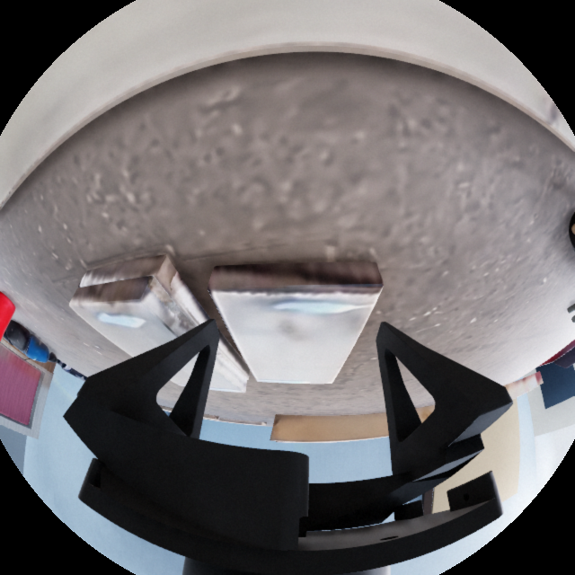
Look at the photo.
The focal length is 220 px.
Prompt: Checking: how far is point (269, 145) from my camera right now (metres)?
Response: 0.061 m, roughly.

Prompt: For this image, determine the depth of the long wooden board at (343, 430). [metres]
Response: Around 0.507 m.

Prompt: Report the depth value at point (243, 376). [metres]
Response: Estimated at 0.196 m.

Prompt: Can you measure point (413, 294) to the flat rectangular block at (144, 269) (metres)?
Response: 0.147 m or so.

